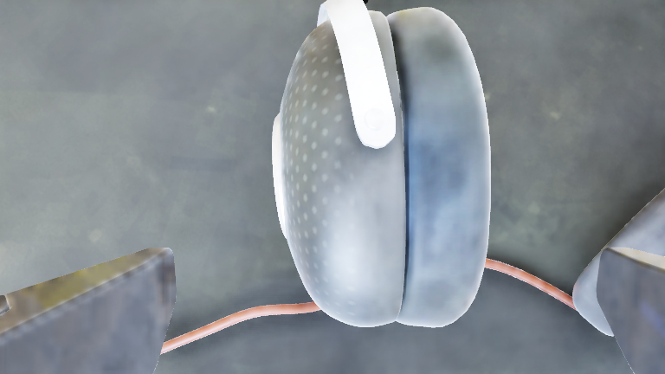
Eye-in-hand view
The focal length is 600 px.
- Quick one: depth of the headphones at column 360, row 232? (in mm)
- about 158 mm
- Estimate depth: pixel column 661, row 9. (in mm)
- about 269 mm
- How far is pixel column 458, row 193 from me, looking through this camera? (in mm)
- about 154 mm
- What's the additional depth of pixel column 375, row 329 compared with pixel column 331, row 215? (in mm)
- about 85 mm
